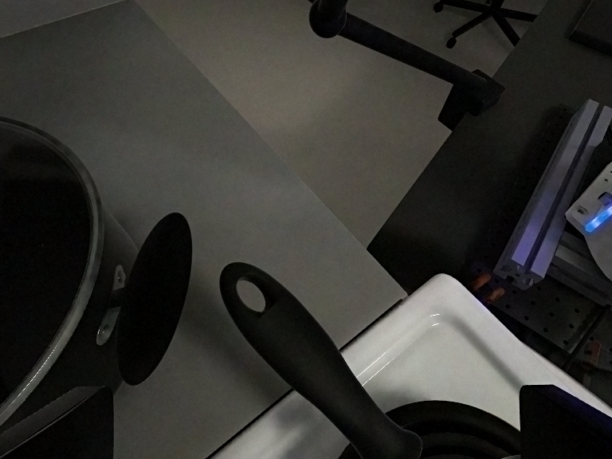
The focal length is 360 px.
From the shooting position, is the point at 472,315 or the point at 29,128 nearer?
the point at 29,128

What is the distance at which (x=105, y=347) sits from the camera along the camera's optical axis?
21.5 centimetres

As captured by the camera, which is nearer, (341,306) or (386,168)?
(341,306)

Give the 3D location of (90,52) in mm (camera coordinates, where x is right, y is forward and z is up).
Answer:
(-270, 448, 222)

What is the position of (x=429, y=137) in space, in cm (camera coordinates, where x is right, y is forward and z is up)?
(58.0, 167.4, 43.1)

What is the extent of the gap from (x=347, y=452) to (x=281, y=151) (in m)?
1.444

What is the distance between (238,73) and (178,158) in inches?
65.39

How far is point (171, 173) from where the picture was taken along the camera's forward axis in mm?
359

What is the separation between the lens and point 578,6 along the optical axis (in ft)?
2.845

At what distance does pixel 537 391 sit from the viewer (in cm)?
7.1

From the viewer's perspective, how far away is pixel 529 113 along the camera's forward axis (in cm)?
67.4

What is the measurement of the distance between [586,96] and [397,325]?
717mm

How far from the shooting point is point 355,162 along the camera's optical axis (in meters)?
1.579

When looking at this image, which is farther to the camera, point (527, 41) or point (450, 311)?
point (527, 41)

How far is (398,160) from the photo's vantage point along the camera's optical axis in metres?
1.594

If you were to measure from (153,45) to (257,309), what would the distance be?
0.381 m

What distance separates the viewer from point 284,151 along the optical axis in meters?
1.594
